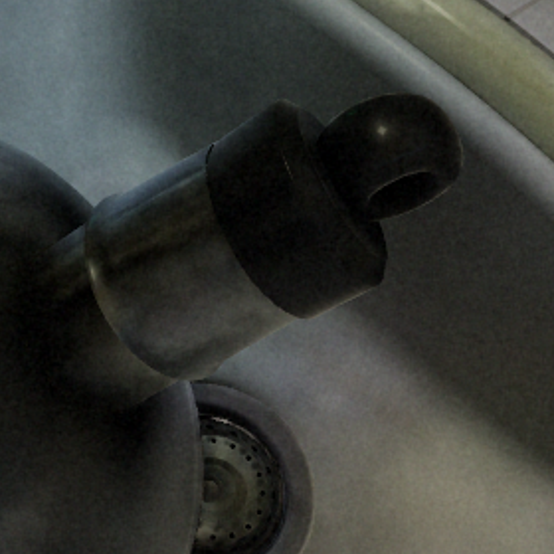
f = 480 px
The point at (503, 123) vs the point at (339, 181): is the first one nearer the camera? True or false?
False.
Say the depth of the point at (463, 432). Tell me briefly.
Depth: 23.5 centimetres.
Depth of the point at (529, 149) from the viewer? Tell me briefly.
About 13.0 centimetres from the camera.
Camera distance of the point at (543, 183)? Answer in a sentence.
I'd say 13.0 centimetres.
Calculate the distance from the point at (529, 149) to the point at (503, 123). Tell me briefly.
Approximately 1.2 centimetres.
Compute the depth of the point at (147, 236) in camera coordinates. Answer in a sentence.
Its depth is about 7.4 centimetres.
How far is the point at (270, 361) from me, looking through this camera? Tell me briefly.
25.4 centimetres from the camera.
